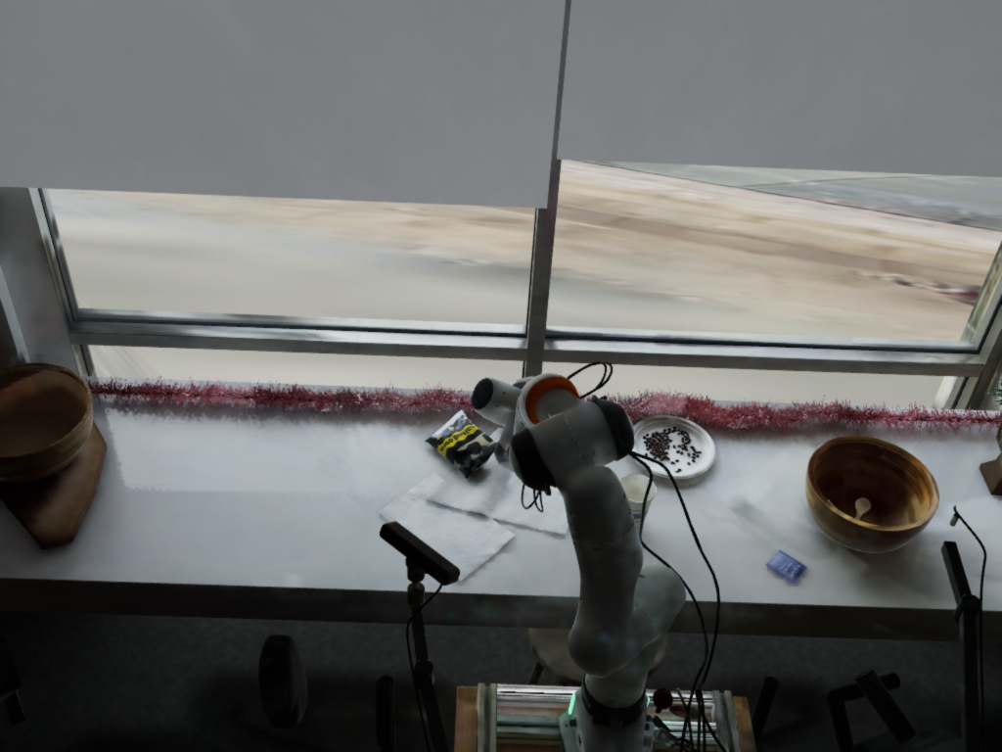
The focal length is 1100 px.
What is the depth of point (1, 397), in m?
2.690
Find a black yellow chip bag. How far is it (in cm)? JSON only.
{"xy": [467, 442], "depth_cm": 269.2}
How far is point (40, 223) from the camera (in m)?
2.703
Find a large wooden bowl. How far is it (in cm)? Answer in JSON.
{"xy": [894, 499], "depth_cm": 263.6}
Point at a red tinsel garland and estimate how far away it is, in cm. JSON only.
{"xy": [751, 412], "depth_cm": 284.8}
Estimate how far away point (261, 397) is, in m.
2.812
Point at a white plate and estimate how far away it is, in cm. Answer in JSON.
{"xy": [649, 426], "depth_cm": 282.4}
